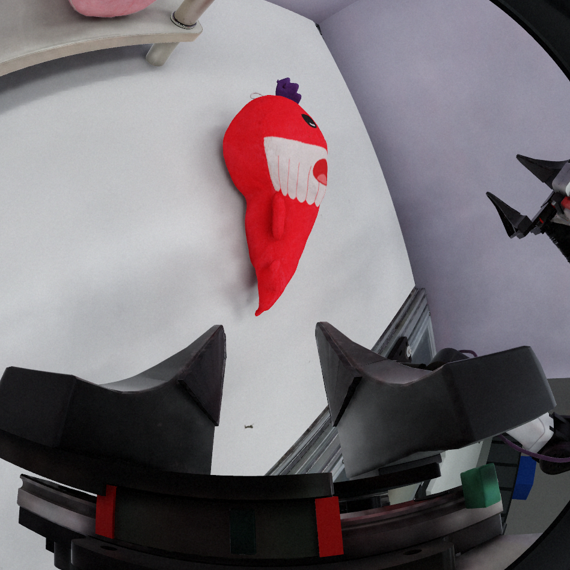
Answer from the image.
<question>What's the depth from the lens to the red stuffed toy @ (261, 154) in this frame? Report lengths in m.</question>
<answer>around 0.238 m</answer>
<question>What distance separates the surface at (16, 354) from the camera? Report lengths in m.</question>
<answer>around 0.143 m</answer>
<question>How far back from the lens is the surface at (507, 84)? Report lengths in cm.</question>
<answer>around 36.5 cm</answer>
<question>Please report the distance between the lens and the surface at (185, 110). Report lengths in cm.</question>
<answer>around 26.1 cm</answer>
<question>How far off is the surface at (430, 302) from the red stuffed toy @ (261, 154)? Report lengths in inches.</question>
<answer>around 25.7 in</answer>
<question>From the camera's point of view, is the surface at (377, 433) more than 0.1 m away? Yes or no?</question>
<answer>no</answer>
